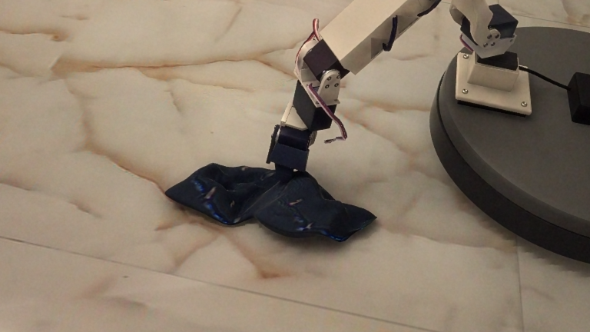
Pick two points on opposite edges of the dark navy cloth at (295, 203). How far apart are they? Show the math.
Physical span ≈ 22.0 cm
Opposite edges: (165, 192), (368, 210)
Apparent span = √((368 - 165)² + (210 - 192)²) = 204 px
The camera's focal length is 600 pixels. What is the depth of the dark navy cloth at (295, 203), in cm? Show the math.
Distance from the camera = focal length · physical span / apparent span = 600 · 22.0 / 204 = 64.7 cm
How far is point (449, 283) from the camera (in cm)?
60.3
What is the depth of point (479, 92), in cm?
66.7
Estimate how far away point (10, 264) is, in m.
0.58
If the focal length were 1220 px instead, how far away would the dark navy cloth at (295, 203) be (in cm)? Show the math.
Distance from the camera = focal length · physical span / apparent span = 1220 · 22.0 / 204 = 131.6 cm
